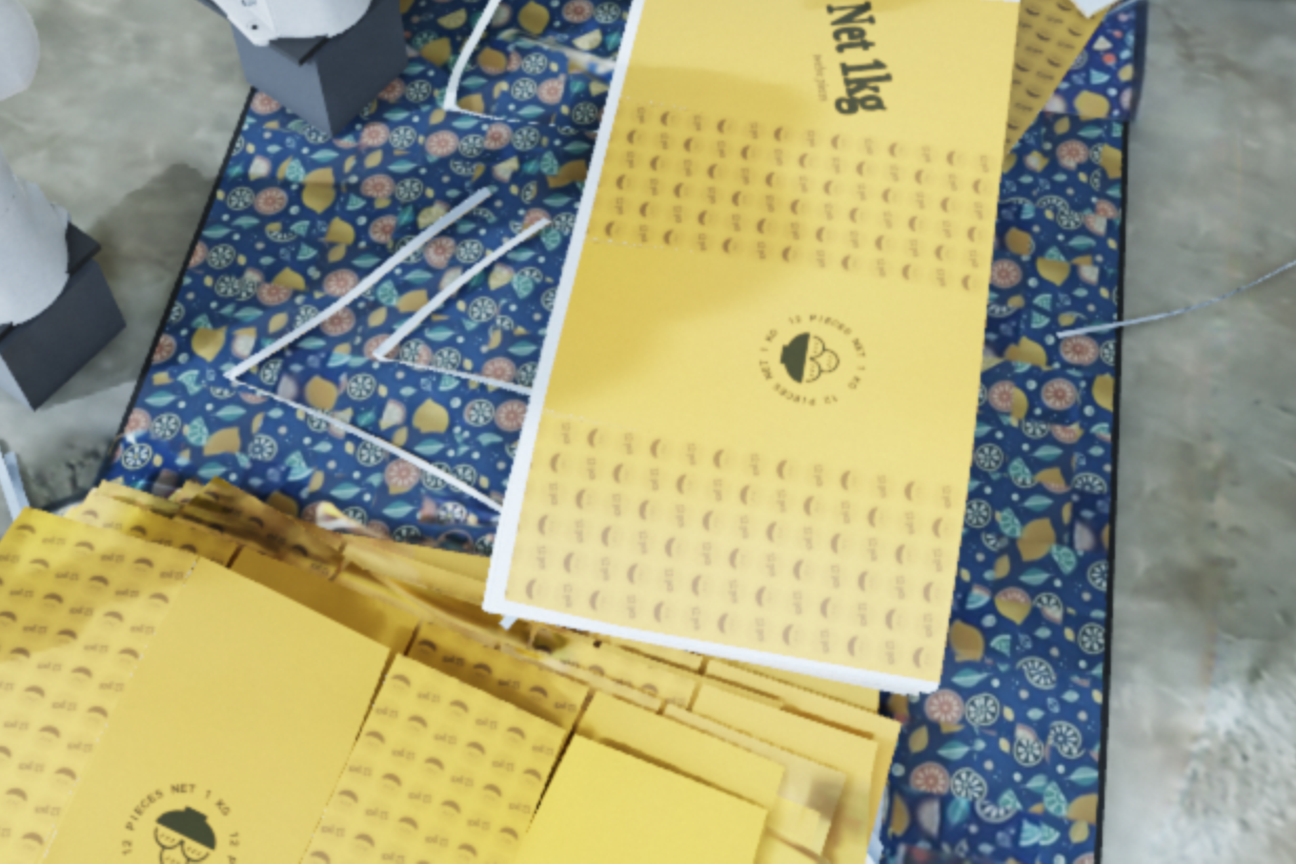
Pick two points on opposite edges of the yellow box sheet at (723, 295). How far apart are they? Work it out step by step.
Actual size: about 39.8 cm
Edges: (576, 271), (984, 338)
Size in the image = sqrt((984 - 576)^2 + (338 - 271)^2) = 413 px
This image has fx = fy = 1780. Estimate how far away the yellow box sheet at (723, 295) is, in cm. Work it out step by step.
Distance = focal length * actual size / size in the image = 1780 * 39.8 / 413 = 171.5 cm
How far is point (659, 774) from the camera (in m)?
1.679
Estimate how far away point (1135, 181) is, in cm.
212.2
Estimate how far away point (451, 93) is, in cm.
216.1
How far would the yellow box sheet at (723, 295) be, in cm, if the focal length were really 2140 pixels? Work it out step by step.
Distance = focal length * actual size / size in the image = 2140 * 39.8 / 413 = 206.2 cm
